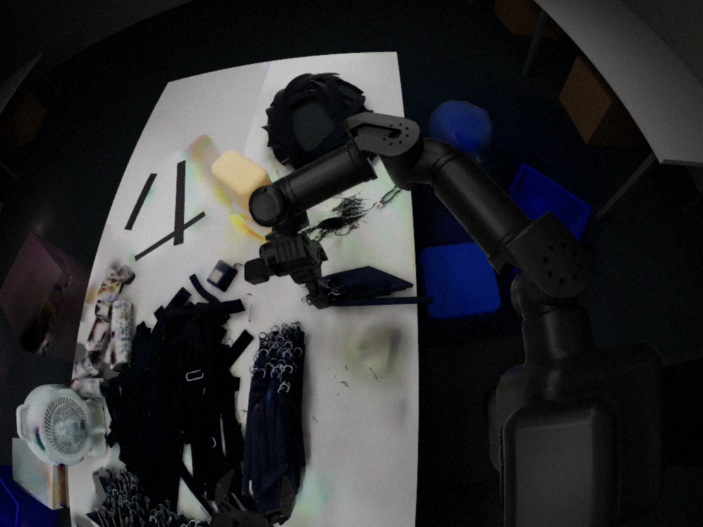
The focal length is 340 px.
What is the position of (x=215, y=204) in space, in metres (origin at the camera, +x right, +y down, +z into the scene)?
(-0.457, -0.197, 1.064)

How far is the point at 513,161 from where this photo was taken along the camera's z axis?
1919 millimetres

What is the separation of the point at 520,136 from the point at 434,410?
1.840m

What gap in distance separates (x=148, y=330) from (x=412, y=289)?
31.26 inches

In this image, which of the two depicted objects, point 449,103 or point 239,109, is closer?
point 239,109

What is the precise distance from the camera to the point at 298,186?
575 mm

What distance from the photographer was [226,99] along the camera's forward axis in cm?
128.1

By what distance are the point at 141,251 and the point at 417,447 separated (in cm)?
105.7

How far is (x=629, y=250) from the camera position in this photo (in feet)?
5.324

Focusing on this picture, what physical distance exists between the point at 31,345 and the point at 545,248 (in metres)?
1.828

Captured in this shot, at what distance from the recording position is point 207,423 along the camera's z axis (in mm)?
789

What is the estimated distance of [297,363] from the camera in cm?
79.8

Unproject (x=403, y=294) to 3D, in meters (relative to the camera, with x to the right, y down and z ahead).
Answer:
(0.138, 0.083, 0.896)

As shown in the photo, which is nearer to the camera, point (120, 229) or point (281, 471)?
point (281, 471)

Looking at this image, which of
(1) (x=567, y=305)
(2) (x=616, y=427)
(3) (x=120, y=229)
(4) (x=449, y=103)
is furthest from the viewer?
(4) (x=449, y=103)

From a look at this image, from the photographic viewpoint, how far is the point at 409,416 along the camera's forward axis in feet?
2.539

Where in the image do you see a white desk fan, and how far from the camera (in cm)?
(67, 419), 67.7 cm

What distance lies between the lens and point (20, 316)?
1034mm
